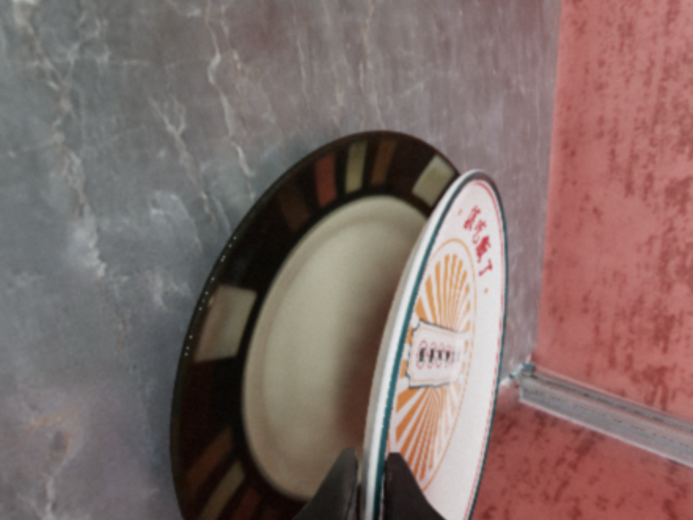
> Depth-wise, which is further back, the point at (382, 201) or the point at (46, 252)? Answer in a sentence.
Given the point at (382, 201) and the point at (46, 252), the farther one from the lens is the point at (382, 201).
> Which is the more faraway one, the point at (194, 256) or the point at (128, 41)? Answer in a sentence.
Of the point at (194, 256) and the point at (128, 41), the camera is farther from the point at (194, 256).
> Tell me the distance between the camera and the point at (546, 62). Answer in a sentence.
Relative to the camera, the point at (546, 62) sits at a depth of 37.1 cm.
